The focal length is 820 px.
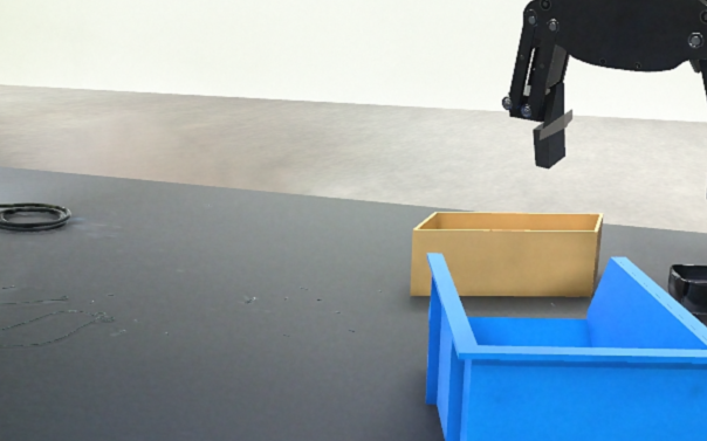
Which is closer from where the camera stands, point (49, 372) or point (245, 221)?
point (49, 372)

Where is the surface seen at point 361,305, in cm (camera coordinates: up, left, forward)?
(-6.3, -0.6, 60.0)

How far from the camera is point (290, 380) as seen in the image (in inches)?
18.61

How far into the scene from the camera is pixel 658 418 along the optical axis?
1.092ft

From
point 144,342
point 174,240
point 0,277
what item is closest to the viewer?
point 144,342

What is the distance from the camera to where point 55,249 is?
726 millimetres

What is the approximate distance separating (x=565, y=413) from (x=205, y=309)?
319mm

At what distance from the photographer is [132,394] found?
45.1 centimetres

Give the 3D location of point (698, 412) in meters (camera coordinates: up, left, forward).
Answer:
(-0.079, -0.141, 0.332)

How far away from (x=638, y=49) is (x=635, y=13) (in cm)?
1.4

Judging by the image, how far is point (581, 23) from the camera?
1.086 ft

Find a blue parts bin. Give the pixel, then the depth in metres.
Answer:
(534, 410), 0.332 metres

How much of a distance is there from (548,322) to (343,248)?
0.285 metres

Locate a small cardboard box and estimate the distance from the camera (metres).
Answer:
[561, 256], 0.621 metres

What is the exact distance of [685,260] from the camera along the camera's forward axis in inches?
29.01

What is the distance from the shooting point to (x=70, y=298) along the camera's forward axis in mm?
601

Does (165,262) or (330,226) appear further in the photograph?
(330,226)

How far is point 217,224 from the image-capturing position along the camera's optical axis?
829mm

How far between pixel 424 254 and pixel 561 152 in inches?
9.58
